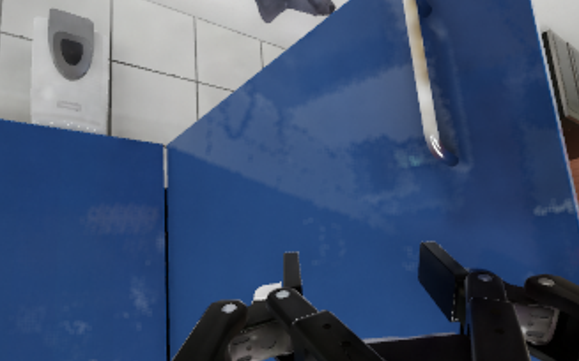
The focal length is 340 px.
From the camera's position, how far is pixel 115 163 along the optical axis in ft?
1.530

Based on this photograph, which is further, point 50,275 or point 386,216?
point 50,275

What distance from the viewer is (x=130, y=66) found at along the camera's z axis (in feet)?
3.042

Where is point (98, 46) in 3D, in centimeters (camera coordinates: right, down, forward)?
(-39.7, -26.0, 80.6)

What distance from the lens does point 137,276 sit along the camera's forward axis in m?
0.427

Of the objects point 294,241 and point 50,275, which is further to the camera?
point 50,275

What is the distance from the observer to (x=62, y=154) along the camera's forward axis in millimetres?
441

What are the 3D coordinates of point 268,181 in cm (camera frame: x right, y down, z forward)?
(-1.8, 0.7, 32.9)

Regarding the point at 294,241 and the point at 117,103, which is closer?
the point at 294,241

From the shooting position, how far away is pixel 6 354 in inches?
13.49

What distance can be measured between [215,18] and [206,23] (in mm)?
29

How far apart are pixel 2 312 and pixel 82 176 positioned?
0.560ft

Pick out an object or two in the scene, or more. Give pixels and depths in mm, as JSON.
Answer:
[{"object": "dispenser", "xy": [66, 39], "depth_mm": 759}]

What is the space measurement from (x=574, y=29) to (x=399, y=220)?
140.8 centimetres

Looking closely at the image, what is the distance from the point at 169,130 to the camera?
91.6cm

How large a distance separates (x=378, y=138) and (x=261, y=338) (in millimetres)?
176

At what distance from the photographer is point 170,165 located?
0.490 metres

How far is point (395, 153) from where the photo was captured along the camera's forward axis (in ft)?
0.771
